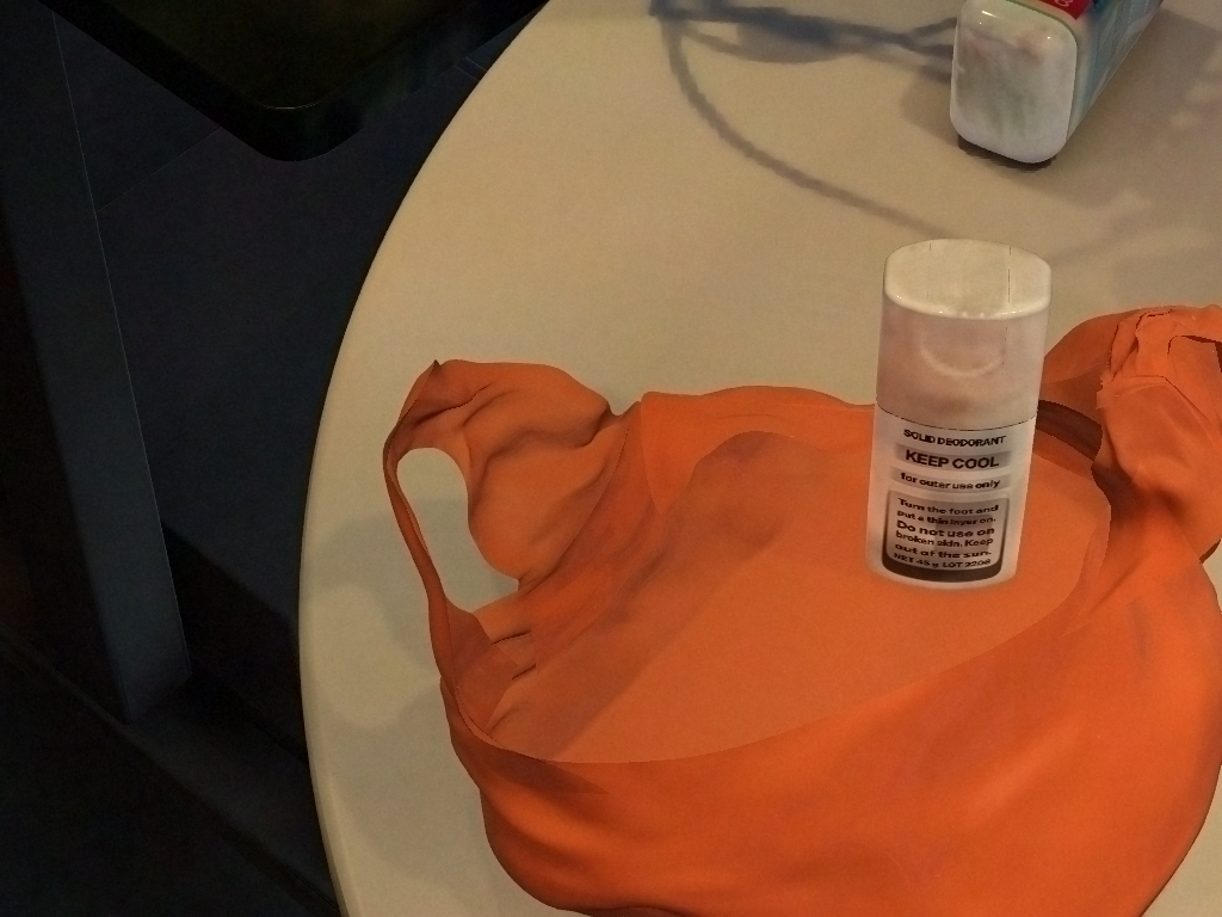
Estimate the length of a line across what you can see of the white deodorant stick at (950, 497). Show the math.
True size ≈ 4.5 cm
Endpoints: (868, 490), (1025, 505)
Size in pixels = √((1025 − 868)² + (505 − 490)²) = 158 px
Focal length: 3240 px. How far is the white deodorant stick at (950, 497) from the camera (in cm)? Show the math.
Distance = focal length × true size / size in pixels = 3240 × 4.5 / 158 = 92.3 cm
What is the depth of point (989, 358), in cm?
87.0
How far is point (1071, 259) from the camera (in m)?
1.04
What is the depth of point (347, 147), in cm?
232.8
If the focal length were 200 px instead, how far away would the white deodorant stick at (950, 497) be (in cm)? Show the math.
Distance = focal length × true size / size in pixels = 200 × 4.5 / 158 = 5.7 cm
